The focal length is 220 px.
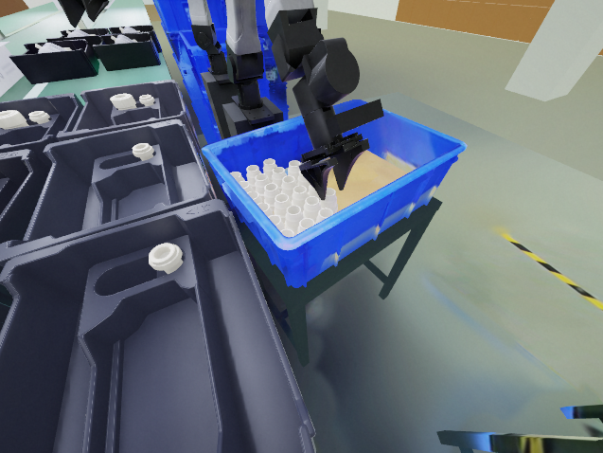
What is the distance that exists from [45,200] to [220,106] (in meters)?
0.747

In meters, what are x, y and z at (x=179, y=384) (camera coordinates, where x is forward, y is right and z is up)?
(0.209, -0.111, -0.147)

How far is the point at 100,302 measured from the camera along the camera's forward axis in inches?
8.81

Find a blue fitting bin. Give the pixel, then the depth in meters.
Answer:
(404,148), 0.587 meters

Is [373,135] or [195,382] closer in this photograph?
[195,382]

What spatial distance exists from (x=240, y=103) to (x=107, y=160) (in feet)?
1.215

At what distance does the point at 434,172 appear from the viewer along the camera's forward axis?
45.7 centimetres

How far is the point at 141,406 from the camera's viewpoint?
200mm

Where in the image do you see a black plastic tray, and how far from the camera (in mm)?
(119,183), 387 mm

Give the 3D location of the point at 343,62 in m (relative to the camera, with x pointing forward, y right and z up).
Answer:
(0.304, 0.060, 0.221)

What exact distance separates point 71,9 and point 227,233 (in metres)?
0.938

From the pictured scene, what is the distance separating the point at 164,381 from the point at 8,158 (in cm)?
40.7

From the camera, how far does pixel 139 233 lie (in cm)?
25.2

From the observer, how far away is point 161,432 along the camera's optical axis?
0.187 m

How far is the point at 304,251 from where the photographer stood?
0.336 meters

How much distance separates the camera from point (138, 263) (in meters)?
0.262

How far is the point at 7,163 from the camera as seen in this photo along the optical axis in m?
0.354

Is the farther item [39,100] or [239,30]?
[39,100]

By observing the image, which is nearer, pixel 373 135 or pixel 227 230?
pixel 227 230

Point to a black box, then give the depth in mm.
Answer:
(117, 52), 942 mm
